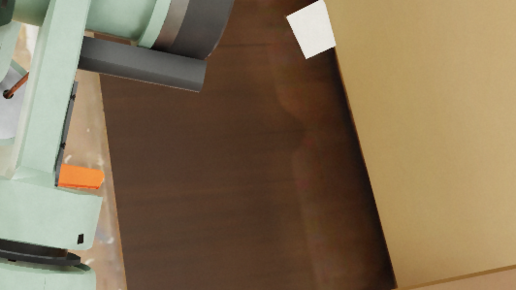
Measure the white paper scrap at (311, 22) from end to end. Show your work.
Actual size ≈ 10.3 cm
Endpoints: (304, 7), (324, 50)
Size in the image = √((324 - 304)² + (50 - 7)²) = 47 px
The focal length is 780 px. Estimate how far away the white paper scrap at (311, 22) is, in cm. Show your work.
Depth = focal length · actual size / size in the image = 780 · 10.3 / 47 = 170.9 cm
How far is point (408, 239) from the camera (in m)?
1.481
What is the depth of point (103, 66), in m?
0.289
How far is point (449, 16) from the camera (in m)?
1.383
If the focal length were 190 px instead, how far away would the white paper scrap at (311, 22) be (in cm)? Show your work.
Depth = focal length · actual size / size in the image = 190 · 10.3 / 47 = 41.6 cm
